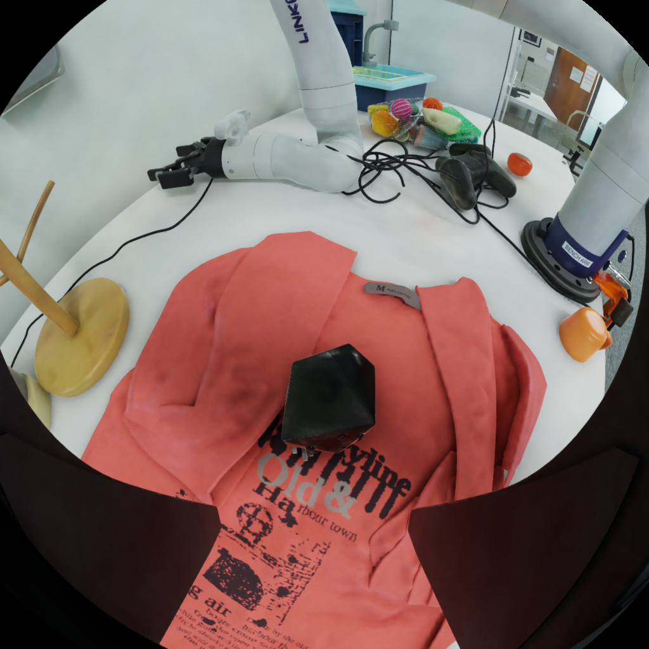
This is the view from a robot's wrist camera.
Prompt: Estimate the distance from the camera to the wooden mug tree @ (97, 339).
Response: The wooden mug tree @ (97, 339) has a depth from the camera of 9.4 in.

Prompt: Would you say the black cable @ (184, 217) sits under 6 in away from the camera? (yes/no)
Response: no

Prompt: hey which is further back, the black faceted block @ (337, 383) or the orange cup @ (591, 333)
Response: Ranking the black faceted block @ (337, 383) and the orange cup @ (591, 333) by depth, the farther comes out as the orange cup.

Prompt: Which is the more distant of the red toy tomato @ (518, 161) and the point at (220, 404)?
Response: Between the red toy tomato @ (518, 161) and the point at (220, 404), the greater distance from the camera belongs to the red toy tomato @ (518, 161).

Prompt: is the point at (342, 356) behind the point at (606, 254) depth-wise
(yes/no)
Response: no

